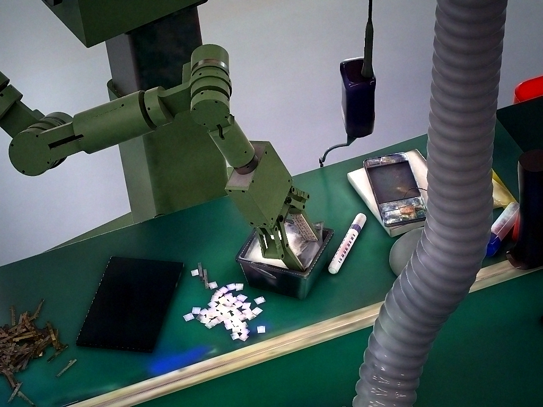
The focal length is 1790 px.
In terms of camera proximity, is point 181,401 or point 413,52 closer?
point 181,401

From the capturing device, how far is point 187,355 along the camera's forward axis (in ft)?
8.883

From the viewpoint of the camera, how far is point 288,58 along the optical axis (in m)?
4.499

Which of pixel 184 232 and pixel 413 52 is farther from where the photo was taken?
pixel 413 52

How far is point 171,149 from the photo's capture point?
3019mm

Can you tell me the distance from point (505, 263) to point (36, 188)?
169.1cm

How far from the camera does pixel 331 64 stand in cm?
446.3

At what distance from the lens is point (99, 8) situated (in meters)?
2.760

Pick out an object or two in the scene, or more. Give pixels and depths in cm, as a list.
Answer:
- thick white slab (363, 191): 292.8 cm
- gray hose (454, 140): 211.2 cm
- black parts bin (289, 285): 276.3 cm
- disassembled phone (392, 204): 288.5 cm

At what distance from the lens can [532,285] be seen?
2.752 m

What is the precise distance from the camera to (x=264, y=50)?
4.533 meters

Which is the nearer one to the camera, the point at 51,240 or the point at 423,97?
the point at 51,240

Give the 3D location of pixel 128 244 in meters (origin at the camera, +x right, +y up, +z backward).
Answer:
(-0.232, -0.066, -2.908)

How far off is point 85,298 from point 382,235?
48.3 cm

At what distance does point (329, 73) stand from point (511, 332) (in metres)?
1.839

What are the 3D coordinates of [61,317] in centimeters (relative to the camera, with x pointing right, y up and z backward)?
(-32.7, -17.7, -279.5)

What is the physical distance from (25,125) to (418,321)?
732mm

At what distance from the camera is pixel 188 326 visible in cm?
275.3
